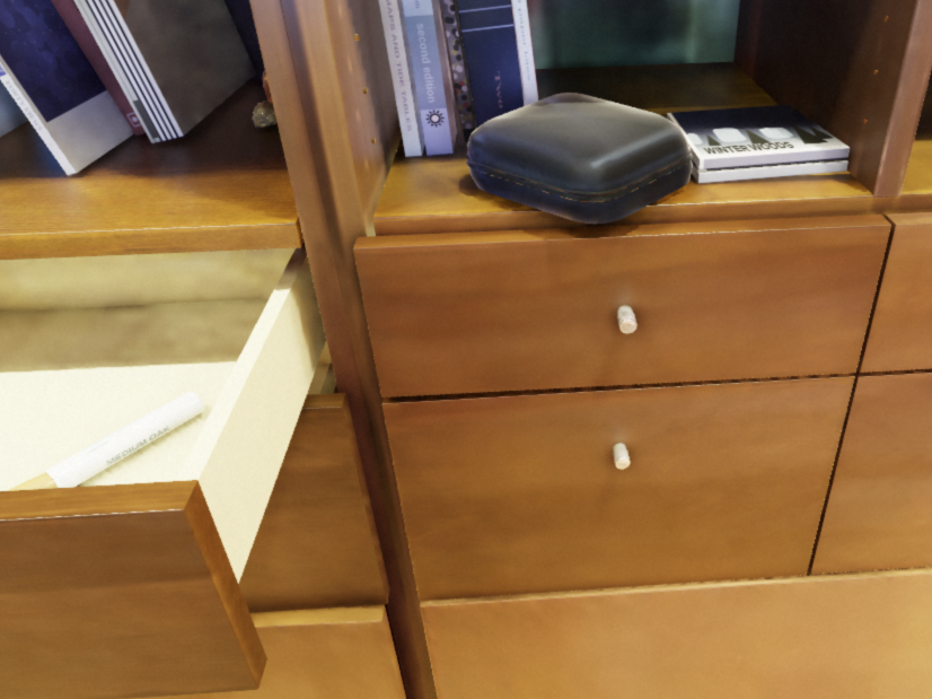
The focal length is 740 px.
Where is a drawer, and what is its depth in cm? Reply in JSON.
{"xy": [642, 468], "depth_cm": 58.4}
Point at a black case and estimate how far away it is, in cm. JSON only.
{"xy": [518, 148], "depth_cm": 46.2}
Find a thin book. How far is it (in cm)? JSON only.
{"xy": [56, 85], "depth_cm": 54.9}
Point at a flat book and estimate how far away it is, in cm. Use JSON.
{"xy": [775, 127], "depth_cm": 55.6}
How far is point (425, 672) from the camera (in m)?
0.739
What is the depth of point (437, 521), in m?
0.602
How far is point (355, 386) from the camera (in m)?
0.545
